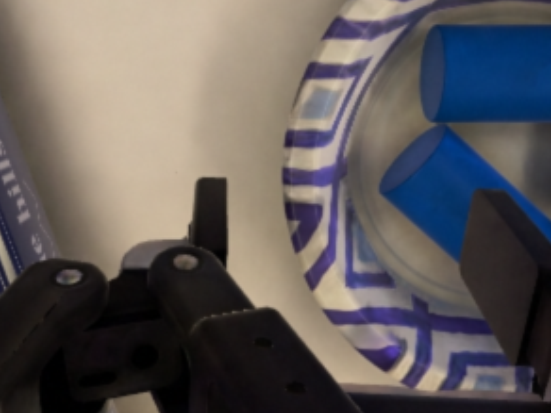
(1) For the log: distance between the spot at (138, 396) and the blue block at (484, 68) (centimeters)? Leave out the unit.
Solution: 16.0
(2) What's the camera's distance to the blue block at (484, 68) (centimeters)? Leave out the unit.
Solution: 21.6
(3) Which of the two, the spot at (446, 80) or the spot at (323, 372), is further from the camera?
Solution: spot at (446, 80)
